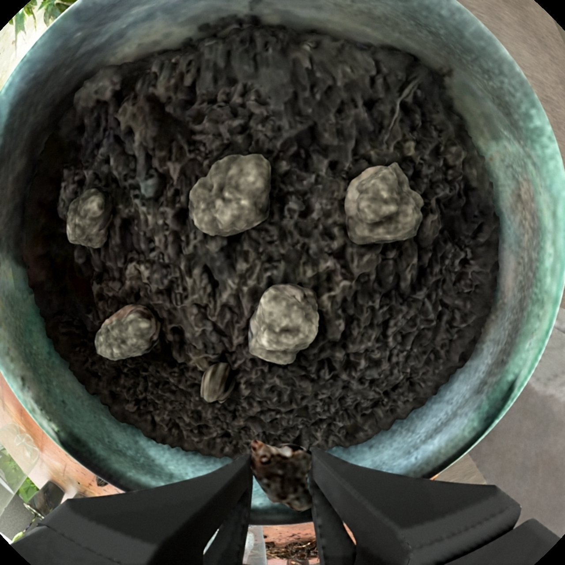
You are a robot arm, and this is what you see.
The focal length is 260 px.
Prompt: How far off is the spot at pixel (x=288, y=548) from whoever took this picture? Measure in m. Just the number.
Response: 0.263

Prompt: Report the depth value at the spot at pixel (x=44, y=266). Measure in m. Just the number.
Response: 0.095

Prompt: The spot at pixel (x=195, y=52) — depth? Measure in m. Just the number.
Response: 0.086

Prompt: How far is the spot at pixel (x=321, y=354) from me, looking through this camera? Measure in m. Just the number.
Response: 0.114

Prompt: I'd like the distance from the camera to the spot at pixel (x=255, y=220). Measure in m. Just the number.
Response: 0.086

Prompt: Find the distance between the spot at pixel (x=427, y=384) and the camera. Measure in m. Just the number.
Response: 0.114

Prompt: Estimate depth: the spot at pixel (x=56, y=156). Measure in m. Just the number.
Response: 0.083

